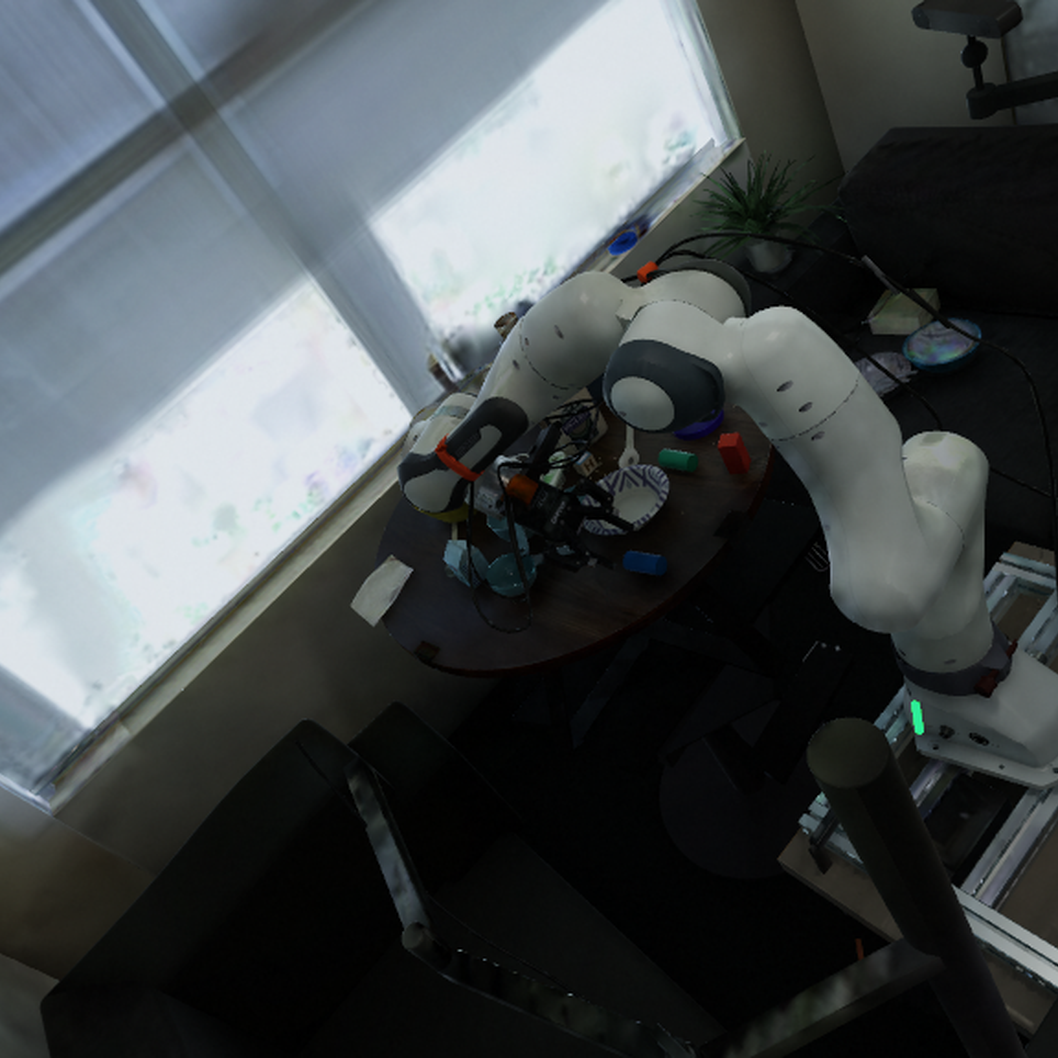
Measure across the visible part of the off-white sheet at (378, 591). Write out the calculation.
Physical size: about 12.2 cm
Edge pixels: (361, 615), (401, 562)
Size in the image = sqrt((401 - 361)^2 + (615 - 562)^2) = 66 px
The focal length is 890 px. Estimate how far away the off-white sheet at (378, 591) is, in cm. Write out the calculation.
Distance from the camera = focal length * physical size / size in the image = 890 * 12.2 / 66 = 164.5 cm
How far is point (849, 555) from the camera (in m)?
0.919
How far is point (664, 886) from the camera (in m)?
2.138
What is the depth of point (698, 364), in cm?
86.2
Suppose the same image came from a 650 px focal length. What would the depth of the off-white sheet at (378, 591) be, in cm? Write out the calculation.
Distance from the camera = focal length * physical size / size in the image = 650 * 12.2 / 66 = 120.2 cm
